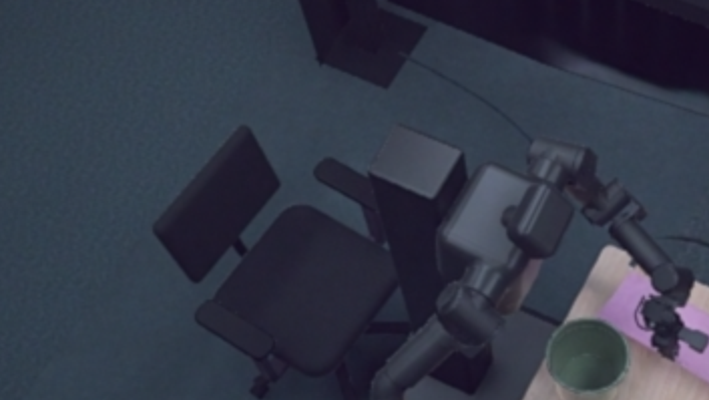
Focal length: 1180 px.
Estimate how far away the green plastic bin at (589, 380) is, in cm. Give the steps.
Actual size ≈ 21.7 cm
Edge pixels: (546, 364), (630, 364)
Apparent size = 630 - 546 = 84 px
Depth = focal length * actual size / apparent size = 1180 * 21.7 / 84 = 304.8 cm
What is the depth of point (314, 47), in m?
4.35
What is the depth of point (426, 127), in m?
4.34
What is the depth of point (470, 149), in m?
4.29
